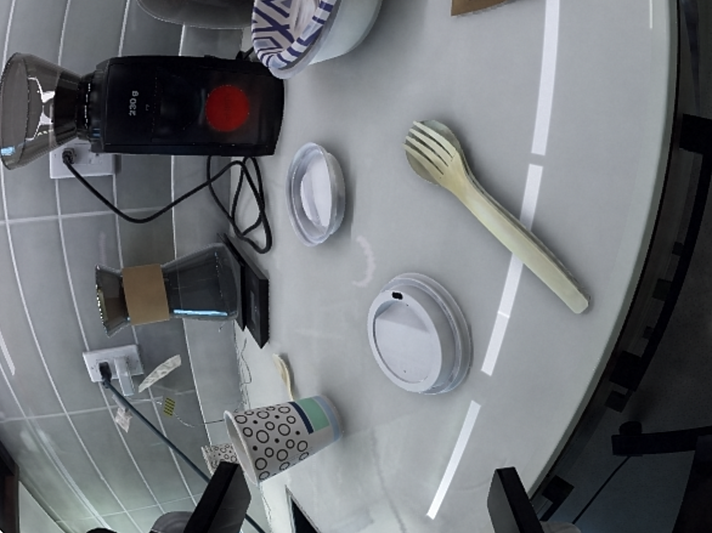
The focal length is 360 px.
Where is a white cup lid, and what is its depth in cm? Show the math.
Location: (315, 197)
Edge pixels: (315, 144), (315, 245)
Apparent span = 245 − 144 = 101 px
Physical span ≈ 9.3 cm
Depth = focal length × physical span / apparent span = 360 × 9.3 / 101 = 33.1 cm
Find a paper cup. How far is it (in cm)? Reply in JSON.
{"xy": [252, 432], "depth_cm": 28.9}
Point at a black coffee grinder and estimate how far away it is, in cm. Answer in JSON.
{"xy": [34, 119], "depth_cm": 23.3}
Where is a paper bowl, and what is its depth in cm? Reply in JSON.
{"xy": [351, 30], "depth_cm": 24.6}
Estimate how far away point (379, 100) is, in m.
0.27
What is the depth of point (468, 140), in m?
0.21
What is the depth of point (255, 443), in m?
0.28
